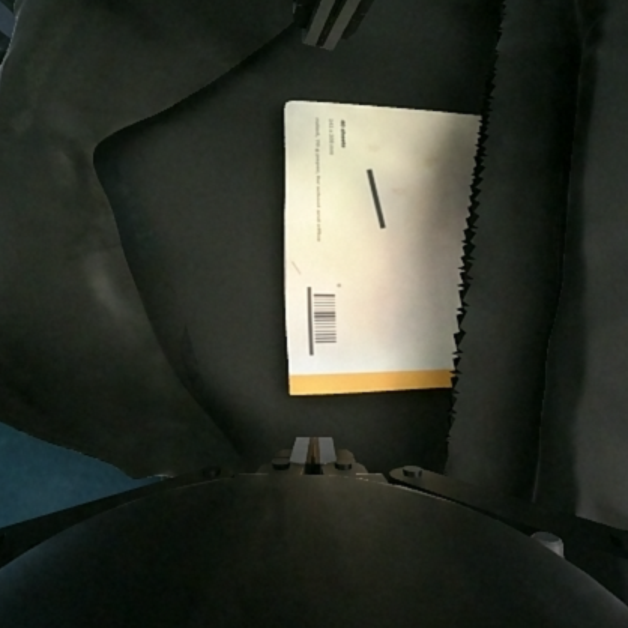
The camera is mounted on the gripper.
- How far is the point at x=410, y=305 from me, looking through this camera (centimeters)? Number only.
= 20.2
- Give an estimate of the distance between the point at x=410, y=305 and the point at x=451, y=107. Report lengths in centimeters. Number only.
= 11.4
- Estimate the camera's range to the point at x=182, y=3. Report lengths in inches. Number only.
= 7.4
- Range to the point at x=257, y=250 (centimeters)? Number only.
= 20.2
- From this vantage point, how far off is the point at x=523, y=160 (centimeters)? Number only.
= 16.3
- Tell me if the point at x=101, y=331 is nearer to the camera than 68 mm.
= No
